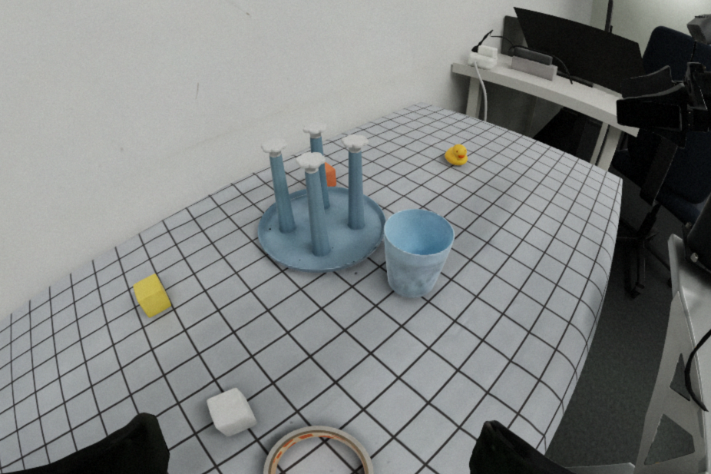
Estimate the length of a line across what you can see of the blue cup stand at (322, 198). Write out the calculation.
True size: about 19.2 cm
Opposite edges: (319, 272), (326, 124)
Size in pixels = sqrt((326 - 319)^2 + (272 - 124)^2) = 148 px
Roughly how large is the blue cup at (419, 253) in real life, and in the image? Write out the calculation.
True size: about 10.0 cm
Opposite edges: (419, 209), (419, 297)
Size in pixels = 297 - 209 = 88 px
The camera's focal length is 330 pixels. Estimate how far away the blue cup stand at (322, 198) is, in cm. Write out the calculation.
Distance from the camera = focal length * true size / size in pixels = 330 * 19.2 / 148 = 42.8 cm
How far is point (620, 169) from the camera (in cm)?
99.4
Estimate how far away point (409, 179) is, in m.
0.57
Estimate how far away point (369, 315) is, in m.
0.35
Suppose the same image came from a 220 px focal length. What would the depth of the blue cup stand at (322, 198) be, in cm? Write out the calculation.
Distance from the camera = focal length * true size / size in pixels = 220 * 19.2 / 148 = 28.5 cm
